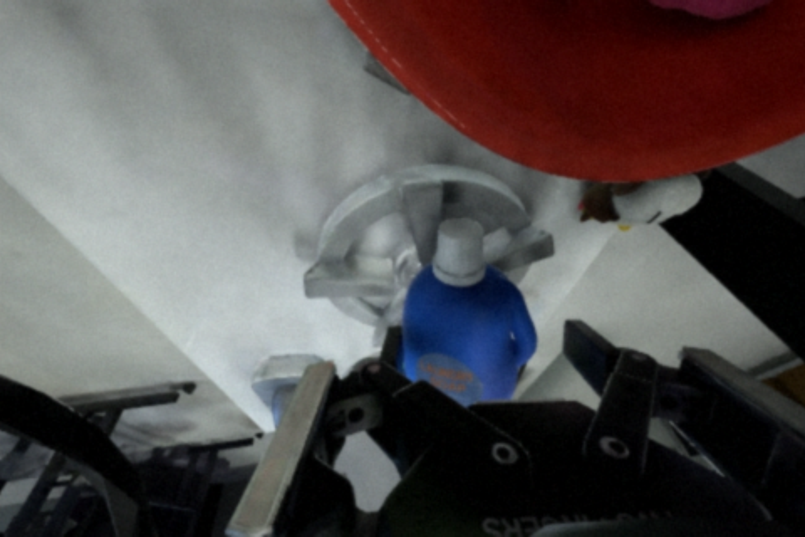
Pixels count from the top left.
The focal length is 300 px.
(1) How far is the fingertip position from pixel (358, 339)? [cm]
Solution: roughly 12.0 cm
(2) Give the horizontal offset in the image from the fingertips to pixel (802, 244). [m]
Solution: My estimate is 0.287 m to the right.
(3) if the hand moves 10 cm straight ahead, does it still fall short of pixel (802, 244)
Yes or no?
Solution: No.
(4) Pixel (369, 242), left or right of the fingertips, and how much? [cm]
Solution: Probably 6.2 cm to the left.
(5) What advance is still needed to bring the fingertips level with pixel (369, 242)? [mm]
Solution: Approximately 7 mm.
